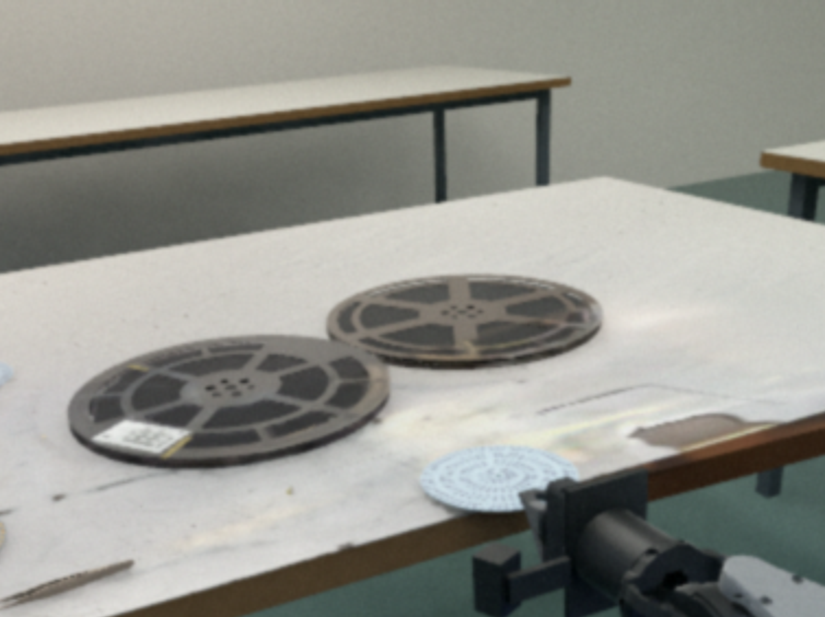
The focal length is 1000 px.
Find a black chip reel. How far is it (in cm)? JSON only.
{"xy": [217, 416], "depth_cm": 95.8}
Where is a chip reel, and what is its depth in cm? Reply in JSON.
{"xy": [506, 309], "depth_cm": 120.2}
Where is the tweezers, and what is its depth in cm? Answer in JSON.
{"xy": [79, 578], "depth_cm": 71.1}
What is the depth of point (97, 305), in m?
1.37
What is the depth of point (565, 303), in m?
1.20
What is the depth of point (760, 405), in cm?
92.3
